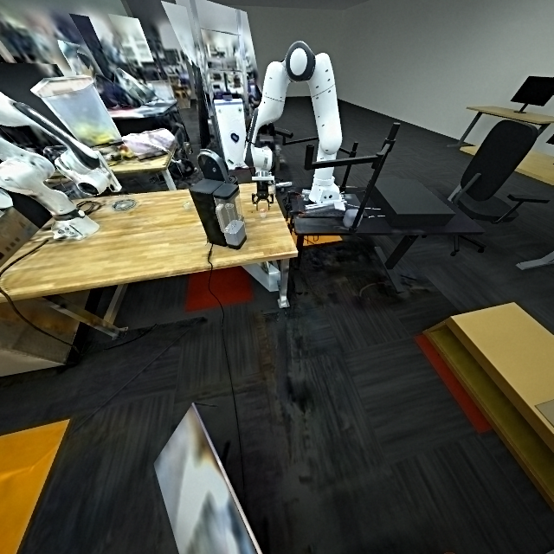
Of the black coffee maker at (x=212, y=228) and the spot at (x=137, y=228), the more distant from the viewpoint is the spot at (x=137, y=228).
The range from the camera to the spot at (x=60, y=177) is 141 cm.
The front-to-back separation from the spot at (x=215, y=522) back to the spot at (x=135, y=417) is 42 cm.
